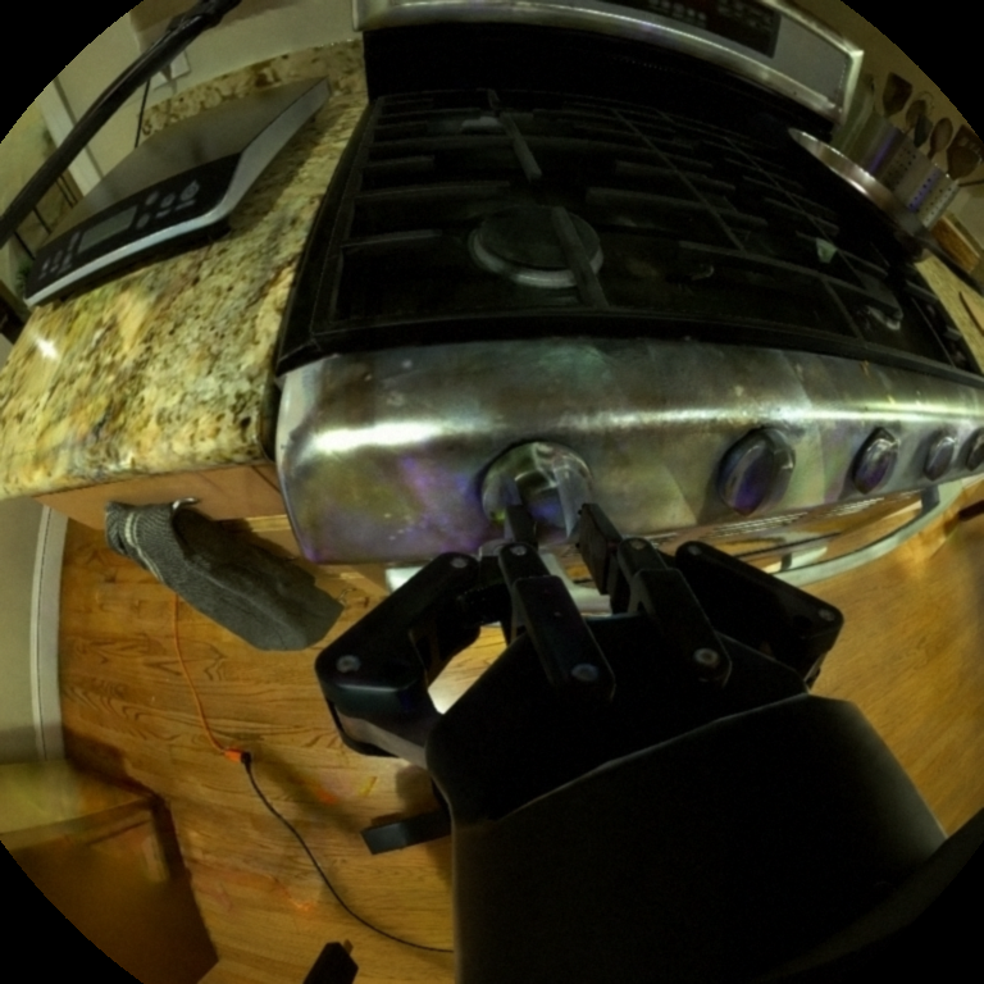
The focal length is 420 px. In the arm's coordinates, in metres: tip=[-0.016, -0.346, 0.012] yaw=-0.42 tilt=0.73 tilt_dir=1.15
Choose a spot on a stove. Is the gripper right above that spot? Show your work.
Stove: pixel (332, 337)
Going straight down, the gripper lands at: (549, 529)
Gap right in the image ≈ -0.097 m
Gap up in the image ≈ 0.085 m
Image right, in the arm's axes = (cos(yaw), sin(yaw)) = (cos(-0.42), sin(-0.42)) = (0.913, -0.408)
Image up, in the arm's axes = (-sin(yaw), cos(yaw)) = (0.408, 0.913)
Move = gap right · image right + gap up · image up = -0.097 · (0.913, -0.408) + 0.085 · (0.408, 0.913) = (-0.054, 0.117) m
New position = tip + move = (-0.016, -0.346) + (-0.054, 0.117) = (-0.070, -0.229) m
Distance to move = √((-0.054)² + 0.117²) = 0.129 m
Lined up (within 0.02 m)? 0.129 ≥ 0.02, so no
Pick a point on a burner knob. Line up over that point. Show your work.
Burner knob: pixel (748, 477)
Going straight down, the gripper lands at: (549, 529)
Gap right in the image ≈ 0.109 m
Gap up in the image ≈ 0.021 m
Image right, in the arm's axes = (cos(yaw), sin(yaw)) = (cos(-0.42), sin(-0.42)) = (0.913, -0.408)
Image up, in the arm's axes = (-sin(yaw), cos(yaw)) = (0.408, 0.913)
Move = gap right · image right + gap up · image up = 0.109 · (0.913, -0.408) + 0.021 · (0.408, 0.913) = (0.108, -0.025) m
New position = tip + move = (-0.016, -0.346) + (0.108, -0.025) = (0.092, -0.371) m
Distance to move = √(0.108² + (-0.025)²) = 0.111 m
Already lined up (within 0.02 m)? 0.111 ≥ 0.02, so no
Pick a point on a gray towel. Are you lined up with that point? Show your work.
Gray towel: pixel (240, 569)
Going straight down, the gripper lands at: (549, 529)
Gap right in the image ≈ -0.288 m
Gap up in the image ≈ 0.024 m (measured in the arm's xy plane; from this camera angle, the point appears below the landing spot)
Image right, in the arm's axes = (cos(yaw), sin(yaw)) = (cos(-0.42), sin(-0.42)) = (0.913, -0.408)
Image up, in the arm's axes = (-sin(yaw), cos(yaw)) = (0.408, 0.913)
Move = gap right · image right + gap up · image up = -0.288 · (0.913, -0.408) + 0.024 · (0.408, 0.913) = (-0.253, 0.139) m
New position = tip + move = (-0.016, -0.346) + (-0.253, 0.139) = (-0.269, -0.207) m
Distance to move = √((-0.253)² + 0.139²) = 0.289 m
Lined up (within 0.02 m)? 0.289 ≥ 0.02, so no
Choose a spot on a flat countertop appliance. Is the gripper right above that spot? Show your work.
Flat countertop appliance: pixel (192, 195)
Going straight down, the gripper lands at: (549, 529)
Gap right in the image ≈ -0.249 m
Gap up in the image ≈ 0.248 m
Image right, in the arm's axes = (cos(yaw), sin(yaw)) = (cos(-0.42), sin(-0.42)) = (0.913, -0.408)
Image up, in the arm's axes = (-sin(yaw), cos(yaw)) = (0.408, 0.913)
Move = gap right · image right + gap up · image up = -0.249 · (0.913, -0.408) + 0.248 · (0.408, 0.913) = (-0.126, 0.328) m
New position = tip + move = (-0.016, -0.346) + (-0.126, 0.328) = (-0.142, -0.018) m
Distance to move = √((-0.126)² + 0.328²) = 0.351 m
Lined up (within 0.02 m)? 0.351 ≥ 0.02, so no
